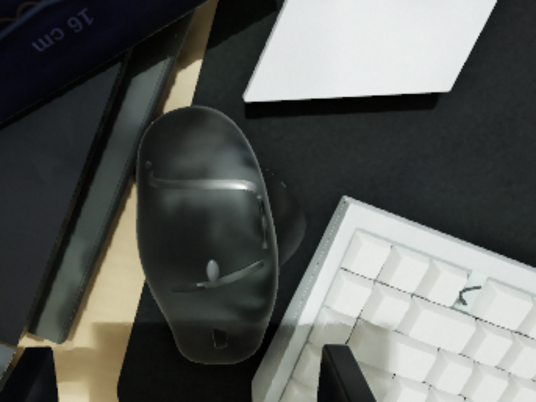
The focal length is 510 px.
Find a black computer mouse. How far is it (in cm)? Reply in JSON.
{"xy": [208, 283], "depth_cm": 21.5}
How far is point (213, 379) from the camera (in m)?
0.285
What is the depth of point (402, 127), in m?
0.231
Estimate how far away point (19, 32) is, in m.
0.163
